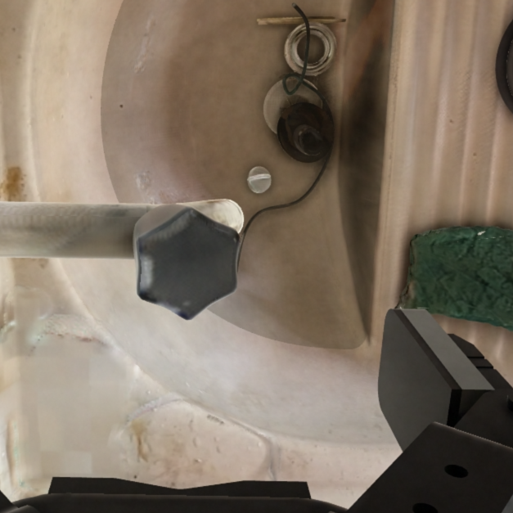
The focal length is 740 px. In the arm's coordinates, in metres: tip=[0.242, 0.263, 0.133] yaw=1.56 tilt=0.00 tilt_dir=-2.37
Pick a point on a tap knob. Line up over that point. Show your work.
Tap knob: at (186, 245)
Where the gripper would land: (182, 272)
Gap right in the image ≈ 0.001 m
Gap up in the image ≈ 0.007 m
Image right, in the arm's axes = (cos(yaw), sin(yaw)) = (cos(1.56), sin(1.56)) = (0.011, 1.000)
Image up, in the arm's axes = (-sin(yaw), cos(yaw)) = (-1.000, 0.011)
Move = gap right × image right + gap up × image up = 0.001 × (0.011, 1.000) + 0.007 × (-1.000, 0.011) = (-0.007, 0.001) m
Target = tip + move = (0.242, 0.263) + (-0.007, 0.001) = (0.235, 0.264) m
Distance to move = √((-0.007)² + 0.001²) = 0.007 m
Already lined up (within 0.02 m)? 0.007 < 0.02, so yes
